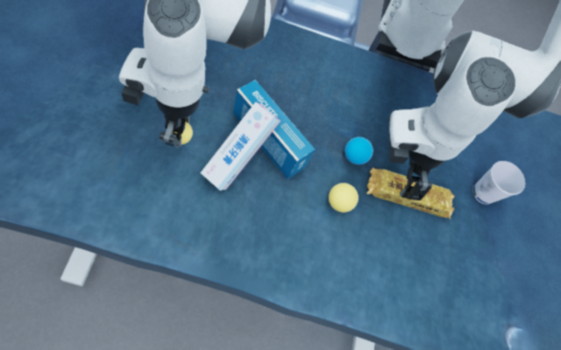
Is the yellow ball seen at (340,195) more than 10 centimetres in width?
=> no
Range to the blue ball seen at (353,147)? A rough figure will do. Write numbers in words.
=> ninety-eight centimetres
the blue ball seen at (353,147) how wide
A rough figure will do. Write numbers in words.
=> six centimetres
